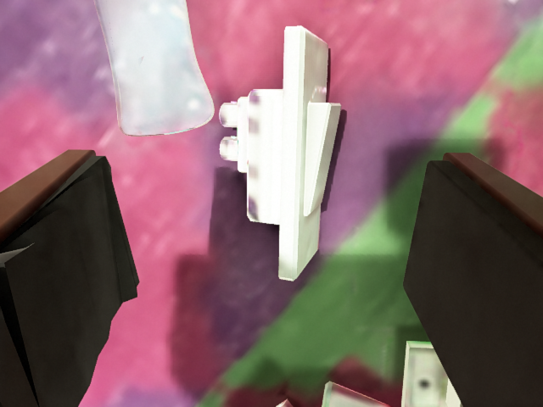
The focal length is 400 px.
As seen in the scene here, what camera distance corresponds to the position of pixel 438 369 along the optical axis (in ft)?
0.385

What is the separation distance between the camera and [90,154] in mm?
61

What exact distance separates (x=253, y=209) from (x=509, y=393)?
63 millimetres

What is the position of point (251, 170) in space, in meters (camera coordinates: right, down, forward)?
(-0.005, -0.008, 0.093)

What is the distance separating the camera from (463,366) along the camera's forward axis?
0.052m

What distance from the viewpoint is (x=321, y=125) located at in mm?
88

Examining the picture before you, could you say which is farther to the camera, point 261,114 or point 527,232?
point 261,114

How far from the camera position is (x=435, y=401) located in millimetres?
120

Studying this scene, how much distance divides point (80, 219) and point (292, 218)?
0.048 metres

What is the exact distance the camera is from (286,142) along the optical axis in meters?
0.086

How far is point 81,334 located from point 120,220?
2.0 centimetres

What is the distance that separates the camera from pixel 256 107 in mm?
89

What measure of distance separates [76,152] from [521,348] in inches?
2.48

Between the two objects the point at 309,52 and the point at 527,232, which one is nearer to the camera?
the point at 527,232

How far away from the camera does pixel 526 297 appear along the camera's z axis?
0.131 feet

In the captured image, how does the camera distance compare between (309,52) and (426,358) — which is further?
(426,358)

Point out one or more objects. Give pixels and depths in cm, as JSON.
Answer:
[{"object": "translucent plastic wrapper", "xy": [162, 56], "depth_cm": 9.6}]

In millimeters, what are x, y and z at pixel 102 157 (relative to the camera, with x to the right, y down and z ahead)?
(-25, -7, 60)
